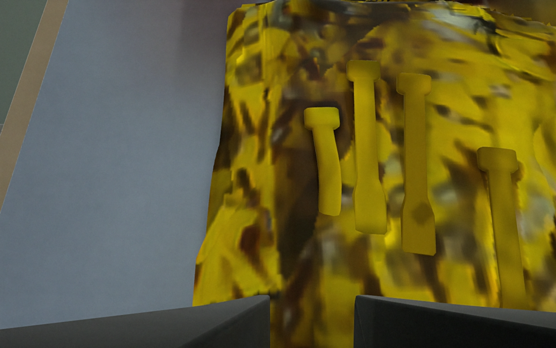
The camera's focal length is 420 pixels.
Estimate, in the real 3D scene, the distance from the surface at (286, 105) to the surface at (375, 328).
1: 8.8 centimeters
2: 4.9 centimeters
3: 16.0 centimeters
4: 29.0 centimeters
1: 8.8 centimeters

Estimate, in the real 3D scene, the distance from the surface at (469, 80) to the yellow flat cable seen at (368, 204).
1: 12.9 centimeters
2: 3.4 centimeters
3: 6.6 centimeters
3: 6.6 centimeters

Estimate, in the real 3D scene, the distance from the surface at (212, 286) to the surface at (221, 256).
0.9 centimeters.

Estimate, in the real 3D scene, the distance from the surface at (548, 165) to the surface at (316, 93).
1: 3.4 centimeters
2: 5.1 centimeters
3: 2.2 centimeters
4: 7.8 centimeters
4: 7.8 centimeters

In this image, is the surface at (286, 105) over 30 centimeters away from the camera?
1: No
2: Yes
1: No

